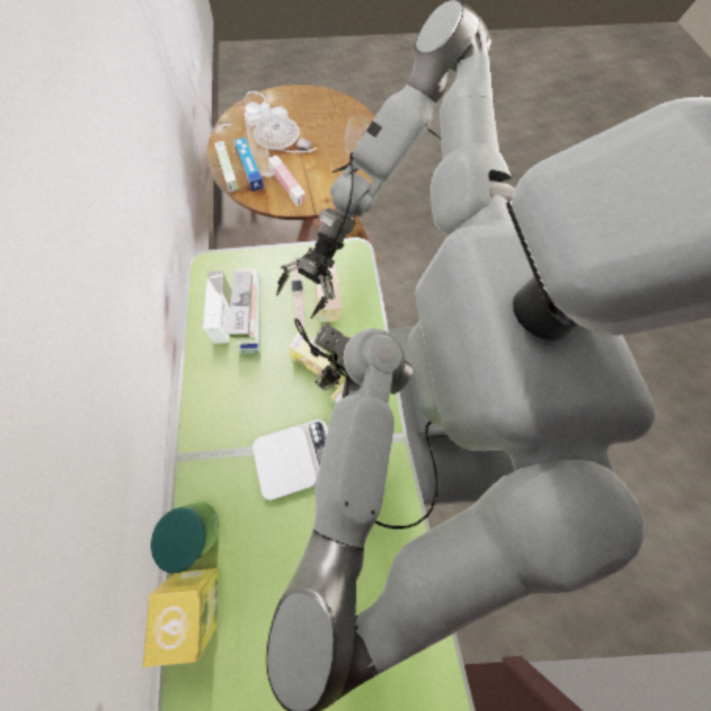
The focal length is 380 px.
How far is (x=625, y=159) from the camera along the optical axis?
0.901ft

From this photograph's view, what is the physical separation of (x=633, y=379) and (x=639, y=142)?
31.0 cm

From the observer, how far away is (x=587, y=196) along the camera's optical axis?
0.942ft

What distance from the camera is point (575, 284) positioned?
29.5 centimetres

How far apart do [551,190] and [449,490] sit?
3.892 feet

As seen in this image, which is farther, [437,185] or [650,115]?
[437,185]

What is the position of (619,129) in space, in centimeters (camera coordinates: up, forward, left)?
(17.1, 28.3, -19.9)

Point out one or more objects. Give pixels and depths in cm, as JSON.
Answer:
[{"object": "green canister", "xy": [167, 548], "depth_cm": 80.2}, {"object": "yellow box", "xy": [195, 592], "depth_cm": 78.9}]

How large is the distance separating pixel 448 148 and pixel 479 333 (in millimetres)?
335

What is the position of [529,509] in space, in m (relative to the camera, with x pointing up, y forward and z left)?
(-0.150, 0.481, -0.176)

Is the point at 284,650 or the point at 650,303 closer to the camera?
the point at 650,303

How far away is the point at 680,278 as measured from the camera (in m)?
0.267

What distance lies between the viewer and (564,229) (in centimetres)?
29.6

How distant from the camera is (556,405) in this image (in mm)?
484

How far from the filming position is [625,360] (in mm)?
510

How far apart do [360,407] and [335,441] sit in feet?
0.207

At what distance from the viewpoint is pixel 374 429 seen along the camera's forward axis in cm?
57.5

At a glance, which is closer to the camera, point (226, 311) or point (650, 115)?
point (650, 115)
